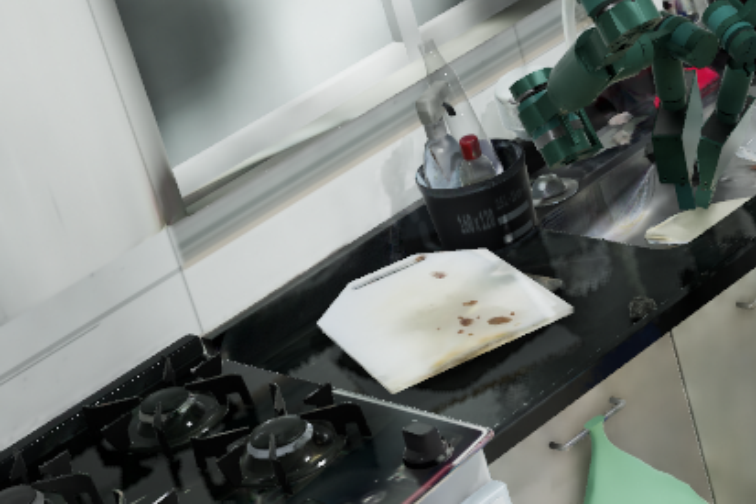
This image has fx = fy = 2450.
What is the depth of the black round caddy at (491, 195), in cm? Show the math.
Actual size ≈ 15.3 cm
Opposite edges: (432, 218), (528, 181)
Size in the image = sqrt((528 - 432)^2 + (218 - 181)^2) = 103 px
Distance from the camera = focal length * actual size / size in the image = 2450 * 15.3 / 103 = 363.9 cm
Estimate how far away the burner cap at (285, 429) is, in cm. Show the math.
Actual size ≈ 7.7 cm
Opposite edges: (249, 442), (307, 422)
Size in the image = sqrt((307 - 249)^2 + (442 - 422)^2) = 61 px
Distance from the camera = focal length * actual size / size in the image = 2450 * 7.7 / 61 = 309.3 cm
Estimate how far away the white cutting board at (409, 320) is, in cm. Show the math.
Actual size ≈ 27.7 cm
Opposite edges: (344, 350), (520, 271)
Size in the image = sqrt((520 - 344)^2 + (350 - 271)^2) = 193 px
Distance from the camera = focal length * actual size / size in the image = 2450 * 27.7 / 193 = 351.6 cm
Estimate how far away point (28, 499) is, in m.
3.090
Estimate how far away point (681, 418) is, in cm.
341.6
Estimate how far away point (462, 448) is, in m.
3.007
